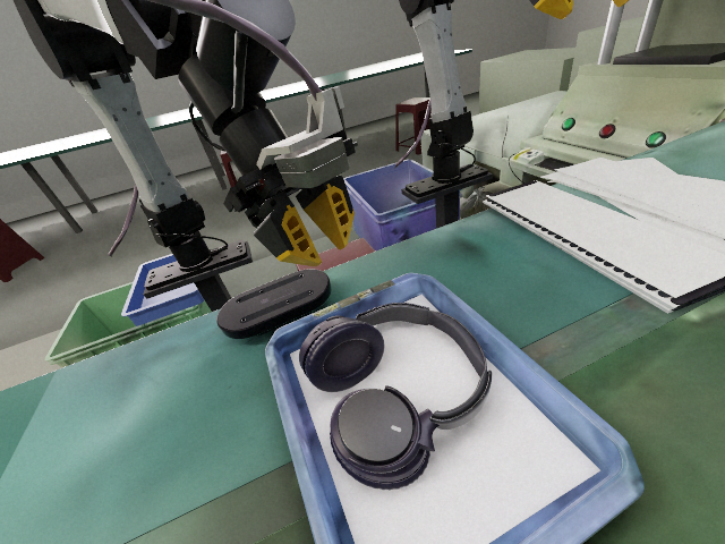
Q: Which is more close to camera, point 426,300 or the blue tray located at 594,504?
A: The blue tray located at 594,504
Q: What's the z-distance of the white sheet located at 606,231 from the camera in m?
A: Around 0.507m
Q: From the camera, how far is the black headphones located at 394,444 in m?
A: Around 0.271m
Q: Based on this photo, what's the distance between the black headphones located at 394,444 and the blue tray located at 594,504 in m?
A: Around 0.145m
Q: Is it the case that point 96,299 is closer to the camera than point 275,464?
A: No
